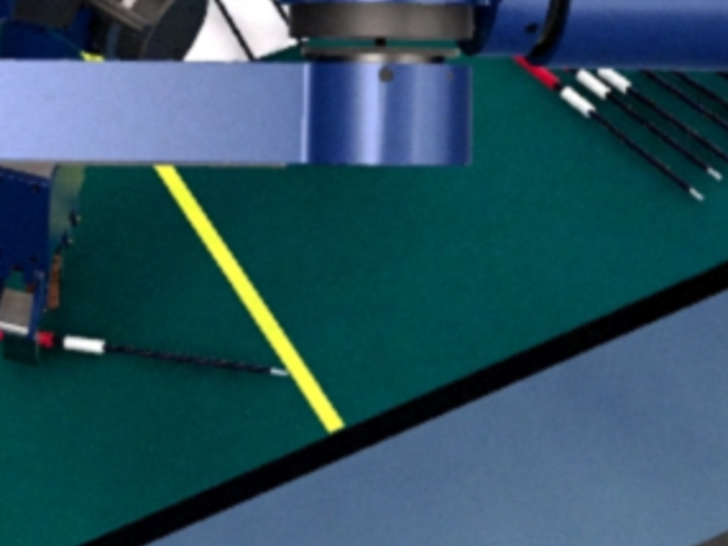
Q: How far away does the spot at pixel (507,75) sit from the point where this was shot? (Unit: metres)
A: 2.30 m
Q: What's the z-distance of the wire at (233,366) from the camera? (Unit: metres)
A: 2.15 m
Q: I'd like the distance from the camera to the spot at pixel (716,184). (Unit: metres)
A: 2.23 m
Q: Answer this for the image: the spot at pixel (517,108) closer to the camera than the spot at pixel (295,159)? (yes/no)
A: No
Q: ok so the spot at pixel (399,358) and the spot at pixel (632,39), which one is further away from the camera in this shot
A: The spot at pixel (399,358)
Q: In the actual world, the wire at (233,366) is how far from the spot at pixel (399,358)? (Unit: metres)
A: 0.10 m
